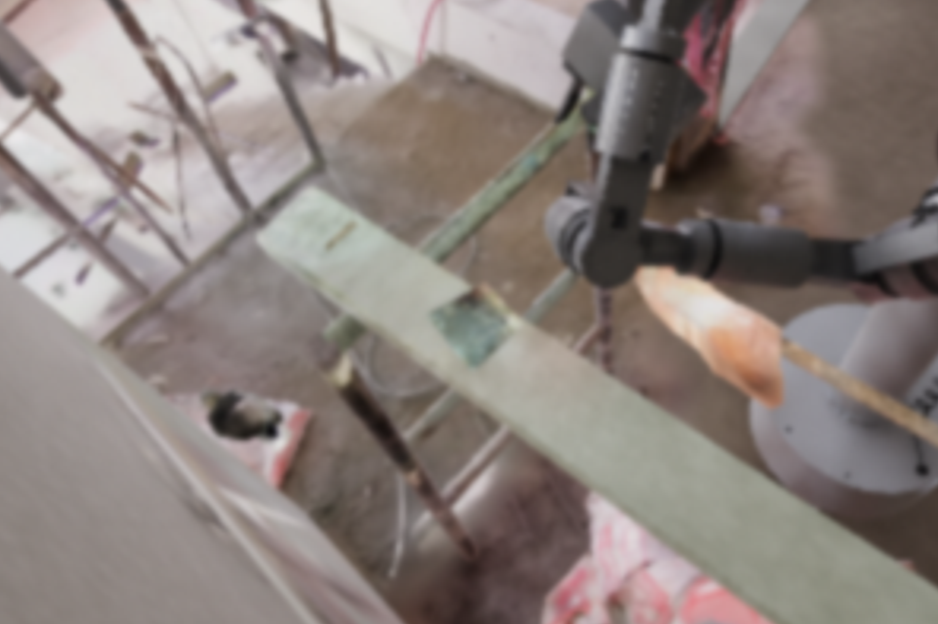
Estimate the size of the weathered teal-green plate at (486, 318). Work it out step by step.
True span ≈ 8.3 cm
Edge pixels: (450, 342), (502, 301)
Apparent span = √((502 - 450)² + (342 - 301)²) = 66 px
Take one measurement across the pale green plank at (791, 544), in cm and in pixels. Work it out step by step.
True span ≈ 11.7 cm
Edge pixels: (751, 607), (814, 510)
Apparent span = √((814 - 751)² + (607 - 510)²) = 116 px
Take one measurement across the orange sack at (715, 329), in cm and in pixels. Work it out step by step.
True span ≈ 12.0 cm
Edge pixels: (700, 352), (734, 301)
Apparent span = √((734 - 700)² + (352 - 301)²) = 61 px
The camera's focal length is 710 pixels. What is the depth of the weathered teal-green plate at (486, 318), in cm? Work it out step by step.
Distance from the camera = focal length × true span / apparent span = 710 × 8.3 / 66 = 89.3 cm
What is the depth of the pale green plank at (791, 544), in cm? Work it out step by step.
Distance from the camera = focal length × true span / apparent span = 710 × 11.7 / 116 = 71.6 cm
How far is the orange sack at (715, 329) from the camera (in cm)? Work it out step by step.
Distance from the camera = focal length × true span / apparent span = 710 × 12.0 / 61 = 139.7 cm
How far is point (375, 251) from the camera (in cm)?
96.7
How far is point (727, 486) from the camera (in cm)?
75.5
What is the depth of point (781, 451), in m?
1.792
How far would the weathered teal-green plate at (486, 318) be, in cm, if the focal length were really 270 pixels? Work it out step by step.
Distance from the camera = focal length × true span / apparent span = 270 × 8.3 / 66 = 34.0 cm
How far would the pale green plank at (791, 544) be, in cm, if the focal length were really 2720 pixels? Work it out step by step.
Distance from the camera = focal length × true span / apparent span = 2720 × 11.7 / 116 = 274.3 cm
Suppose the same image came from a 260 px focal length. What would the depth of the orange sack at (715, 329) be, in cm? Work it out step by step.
Distance from the camera = focal length × true span / apparent span = 260 × 12.0 / 61 = 51.1 cm
